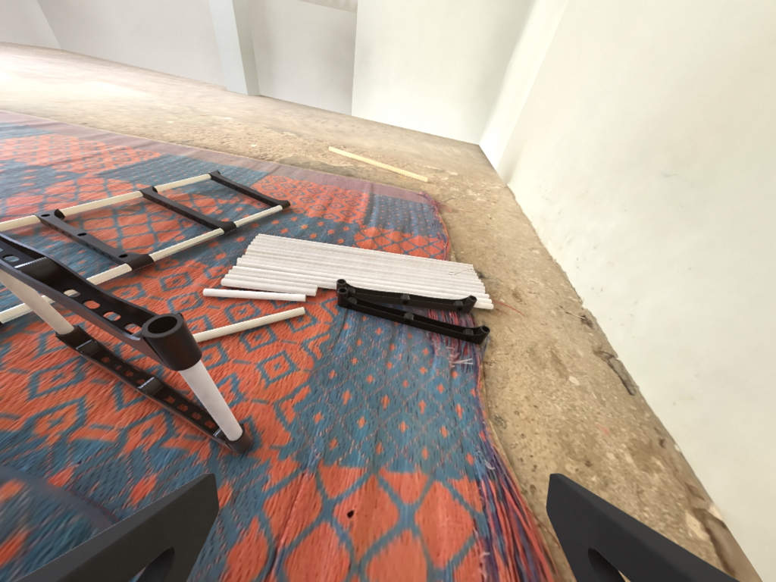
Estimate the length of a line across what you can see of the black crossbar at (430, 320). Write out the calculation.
Actual size ≈ 29.2 cm
Edges: (337, 295), (486, 336)
Size in pixels = √((486 - 337)² + (336 - 295)²) = 155 px
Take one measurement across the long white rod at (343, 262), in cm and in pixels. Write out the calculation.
Actual size ≈ 57.5 cm
Edges: (246, 249), (481, 281)
Size in pixels = √((481 - 246)² + (281 - 249)²) = 237 px
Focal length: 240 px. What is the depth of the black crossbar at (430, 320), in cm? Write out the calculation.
Distance from the camera = focal length × actual size / size in pixels = 240 × 29.2 / 155 = 45.2 cm
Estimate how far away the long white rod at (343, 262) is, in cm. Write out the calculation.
Distance from the camera = focal length × actual size / size in pixels = 240 × 57.5 / 237 = 58.2 cm
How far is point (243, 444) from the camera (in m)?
0.266
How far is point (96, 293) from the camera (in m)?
0.187
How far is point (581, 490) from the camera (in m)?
0.061
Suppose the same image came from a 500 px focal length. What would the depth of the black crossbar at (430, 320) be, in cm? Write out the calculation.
Distance from the camera = focal length × actual size / size in pixels = 500 × 29.2 / 155 = 94.2 cm
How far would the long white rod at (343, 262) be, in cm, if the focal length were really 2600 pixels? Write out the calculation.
Distance from the camera = focal length × actual size / size in pixels = 2600 × 57.5 / 237 = 630.8 cm
